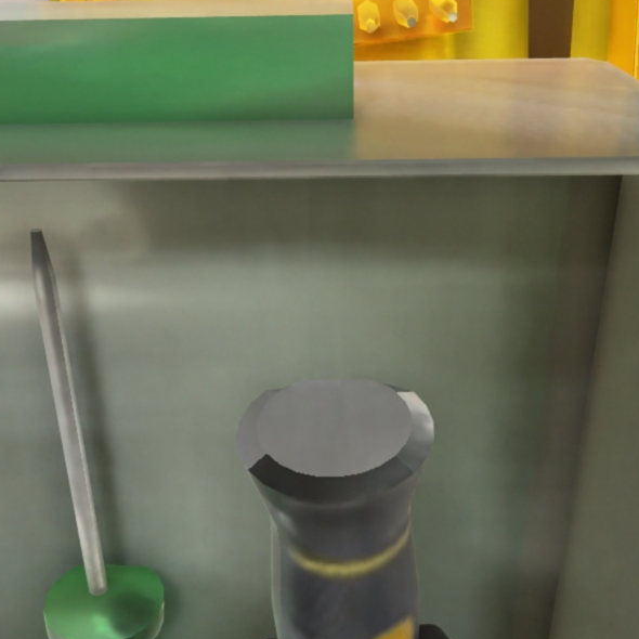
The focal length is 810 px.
How far is the spot at (x=633, y=82) from the green screwdriver at (x=115, y=629)? Answer in millimetres.
Straight line: 119 mm.

Am I right that the spot at (x=353, y=393) is closer to the camera than the spot at (x=296, y=308), or not? Yes or no?
Yes

How far does the green screwdriver at (x=115, y=629) lie from the point of view of this shot? Answer in millimetres.
The camera is 141 mm from the green screwdriver at (x=115, y=629).

